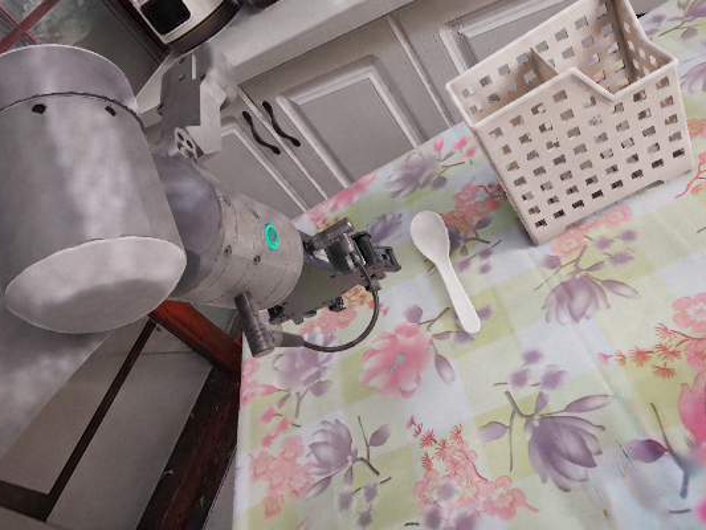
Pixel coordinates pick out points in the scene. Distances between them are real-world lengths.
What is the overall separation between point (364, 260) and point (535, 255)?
0.221 m

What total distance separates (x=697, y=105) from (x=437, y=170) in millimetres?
268

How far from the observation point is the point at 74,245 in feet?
0.509

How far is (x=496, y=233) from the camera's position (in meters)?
0.566

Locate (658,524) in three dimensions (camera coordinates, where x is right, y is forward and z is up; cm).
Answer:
(18.5, 34.4, -15.7)

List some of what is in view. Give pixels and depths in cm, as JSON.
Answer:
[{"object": "white spoon", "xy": [433, 243], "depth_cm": 59.8}, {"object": "cream utensil holder", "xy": [560, 80], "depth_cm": 41.4}]

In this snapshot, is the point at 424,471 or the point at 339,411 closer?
the point at 424,471

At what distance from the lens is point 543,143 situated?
45.1 centimetres

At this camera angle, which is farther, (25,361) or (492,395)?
(492,395)

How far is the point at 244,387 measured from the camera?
0.625 m

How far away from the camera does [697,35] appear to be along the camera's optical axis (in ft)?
1.938

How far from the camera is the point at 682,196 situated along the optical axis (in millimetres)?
478

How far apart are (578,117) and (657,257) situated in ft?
0.425

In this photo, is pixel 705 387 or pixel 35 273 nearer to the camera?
pixel 35 273

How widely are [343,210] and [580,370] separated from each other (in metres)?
0.395

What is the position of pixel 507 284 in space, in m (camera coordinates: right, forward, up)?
(0.143, 0.517, -0.018)

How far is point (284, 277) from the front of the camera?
27.6 centimetres

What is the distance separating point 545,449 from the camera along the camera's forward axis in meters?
0.407
